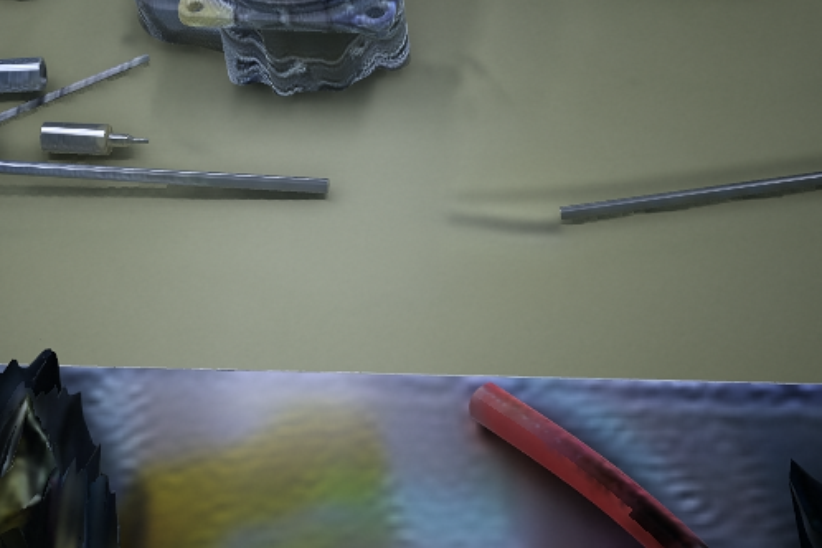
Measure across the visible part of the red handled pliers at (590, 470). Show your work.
Real span ≈ 1.3 cm
Opposite edges: (576, 490), (602, 455)
Apparent span = sqrt((602 - 576)^2 + (490 - 455)^2) = 44 px
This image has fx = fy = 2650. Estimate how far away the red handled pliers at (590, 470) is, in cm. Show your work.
Distance = focal length * real span / apparent span = 2650 * 1.3 / 44 = 78.3 cm
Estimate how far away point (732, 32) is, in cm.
107.8
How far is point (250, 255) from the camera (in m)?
1.015
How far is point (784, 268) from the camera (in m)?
0.972
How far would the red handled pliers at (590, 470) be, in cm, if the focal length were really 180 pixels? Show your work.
Distance = focal length * real span / apparent span = 180 * 1.3 / 44 = 5.3 cm
